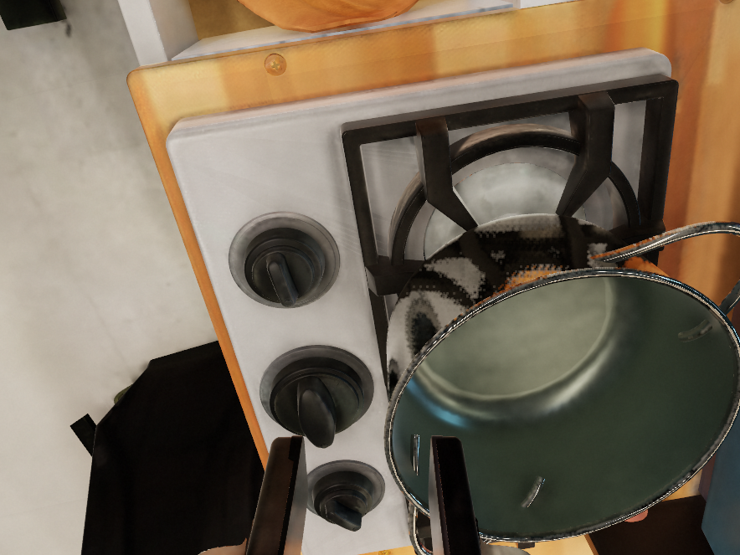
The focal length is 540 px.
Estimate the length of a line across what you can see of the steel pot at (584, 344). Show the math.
Physical size ≈ 13.3 cm
Opposite edges: (567, 538), (578, 218)
Size in the image = √((578 - 567)² + (538 - 218)²) = 320 px
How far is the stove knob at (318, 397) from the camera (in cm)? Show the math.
Physical size ≈ 4.8 cm
Opposite edges: (277, 374), (356, 419)
Size in the image = √((356 - 277)² + (419 - 374)²) = 91 px
Distance = focal length × physical size / size in the image = 540 × 4.8 / 91 = 28.5 cm
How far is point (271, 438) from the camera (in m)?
0.300
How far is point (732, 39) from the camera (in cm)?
23.6
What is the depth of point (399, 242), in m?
0.235
